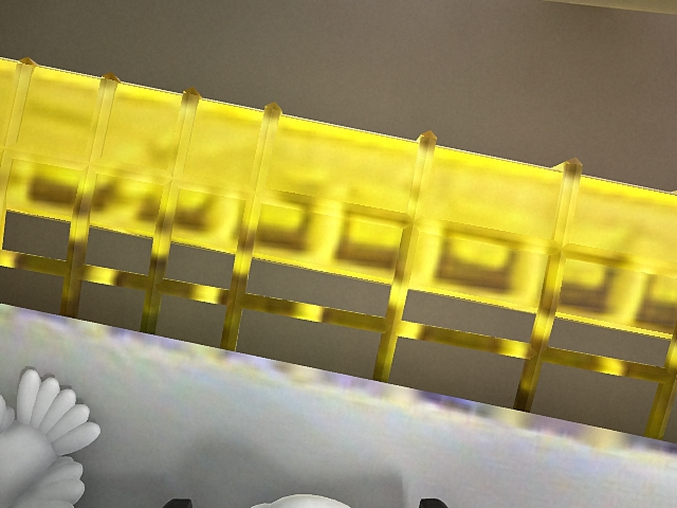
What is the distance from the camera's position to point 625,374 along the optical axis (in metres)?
0.110

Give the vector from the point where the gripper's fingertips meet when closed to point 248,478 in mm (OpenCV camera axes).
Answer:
(-10, -6, 7)

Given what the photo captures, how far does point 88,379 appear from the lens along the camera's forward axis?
0.109m

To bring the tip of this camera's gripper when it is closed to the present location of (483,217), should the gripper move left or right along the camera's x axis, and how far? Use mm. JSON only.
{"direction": "right", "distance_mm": 28}

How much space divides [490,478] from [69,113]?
87mm

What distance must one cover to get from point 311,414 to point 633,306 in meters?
0.054

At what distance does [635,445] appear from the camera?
0.109 m

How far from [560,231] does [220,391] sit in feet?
0.191

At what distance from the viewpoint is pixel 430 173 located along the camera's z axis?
10.9 centimetres

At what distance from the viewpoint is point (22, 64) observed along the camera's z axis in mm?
108

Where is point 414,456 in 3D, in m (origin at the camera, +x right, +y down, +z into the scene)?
(0.012, 0.032, 0.110)

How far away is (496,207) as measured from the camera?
0.363ft

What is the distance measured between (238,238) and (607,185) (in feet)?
0.194

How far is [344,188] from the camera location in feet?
0.361

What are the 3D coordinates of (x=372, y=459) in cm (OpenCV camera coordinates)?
(0.5, 3.2, 11.0)

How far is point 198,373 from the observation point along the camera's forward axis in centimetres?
10.8

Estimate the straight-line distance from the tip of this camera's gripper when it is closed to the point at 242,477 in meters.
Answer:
0.014

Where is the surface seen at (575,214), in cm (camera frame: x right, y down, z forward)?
(3.8, -0.6, 11.1)

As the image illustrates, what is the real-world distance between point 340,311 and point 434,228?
0.064ft

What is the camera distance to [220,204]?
10.9cm
